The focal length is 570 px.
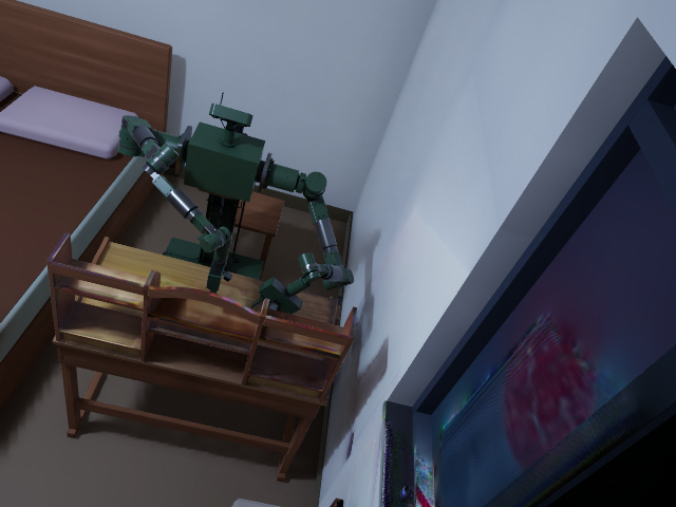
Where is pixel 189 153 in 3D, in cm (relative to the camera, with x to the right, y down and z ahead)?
(-56.7, -38.2, 216.5)

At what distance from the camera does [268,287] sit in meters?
2.043

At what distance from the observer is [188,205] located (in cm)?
187.9

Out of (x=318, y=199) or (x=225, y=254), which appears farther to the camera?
(x=318, y=199)

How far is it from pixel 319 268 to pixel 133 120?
0.891 metres

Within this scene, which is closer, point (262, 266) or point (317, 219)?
point (317, 219)

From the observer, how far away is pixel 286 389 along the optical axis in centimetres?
204.7

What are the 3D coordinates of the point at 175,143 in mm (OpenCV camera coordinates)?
(-631, -429, 2204)

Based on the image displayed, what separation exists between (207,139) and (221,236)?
1.664 ft

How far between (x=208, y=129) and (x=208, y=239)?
23.48 inches

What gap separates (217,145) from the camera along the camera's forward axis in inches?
85.71

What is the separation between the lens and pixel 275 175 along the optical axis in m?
2.252

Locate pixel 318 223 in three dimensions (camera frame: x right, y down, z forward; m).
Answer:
(-0.080, -0.124, 2.328)

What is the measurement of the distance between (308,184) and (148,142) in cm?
61.8

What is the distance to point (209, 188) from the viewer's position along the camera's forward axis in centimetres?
227.3

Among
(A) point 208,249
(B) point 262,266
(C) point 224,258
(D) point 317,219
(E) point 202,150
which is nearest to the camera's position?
(A) point 208,249

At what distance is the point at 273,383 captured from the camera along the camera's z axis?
2.031m

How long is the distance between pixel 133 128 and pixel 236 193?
17.78 inches

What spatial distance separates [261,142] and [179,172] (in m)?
0.347

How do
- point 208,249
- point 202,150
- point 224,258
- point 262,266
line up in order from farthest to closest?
point 262,266 → point 202,150 → point 224,258 → point 208,249

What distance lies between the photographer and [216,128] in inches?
88.61

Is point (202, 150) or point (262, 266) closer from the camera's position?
point (202, 150)

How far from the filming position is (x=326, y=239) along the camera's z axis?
231.6 cm
